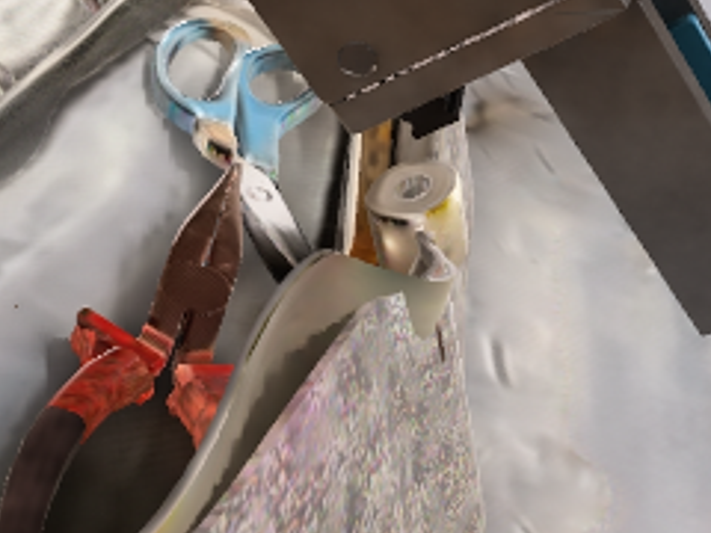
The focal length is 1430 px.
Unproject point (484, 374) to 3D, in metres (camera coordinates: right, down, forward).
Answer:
(0.047, 0.039, 0.526)

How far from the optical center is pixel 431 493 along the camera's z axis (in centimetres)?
41.2

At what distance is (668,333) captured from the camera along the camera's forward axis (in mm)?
550

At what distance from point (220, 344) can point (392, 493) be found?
0.103 meters

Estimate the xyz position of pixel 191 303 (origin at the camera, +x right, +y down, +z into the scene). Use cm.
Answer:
(-5.0, 1.1, 43.3)

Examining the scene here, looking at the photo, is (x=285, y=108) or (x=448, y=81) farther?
(x=285, y=108)

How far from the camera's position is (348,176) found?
1.747ft

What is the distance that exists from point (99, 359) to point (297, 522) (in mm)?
112

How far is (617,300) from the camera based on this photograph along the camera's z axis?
0.562 metres

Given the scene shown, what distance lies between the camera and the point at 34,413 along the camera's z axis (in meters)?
0.398

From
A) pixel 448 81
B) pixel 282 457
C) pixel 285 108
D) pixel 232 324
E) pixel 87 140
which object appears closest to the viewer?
pixel 448 81

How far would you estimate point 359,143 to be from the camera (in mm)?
517

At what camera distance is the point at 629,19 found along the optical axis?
0.236 metres

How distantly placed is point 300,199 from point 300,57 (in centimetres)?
33.2

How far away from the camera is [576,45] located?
24.1 centimetres

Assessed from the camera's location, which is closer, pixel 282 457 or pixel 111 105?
pixel 282 457

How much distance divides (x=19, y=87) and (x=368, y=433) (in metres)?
0.222
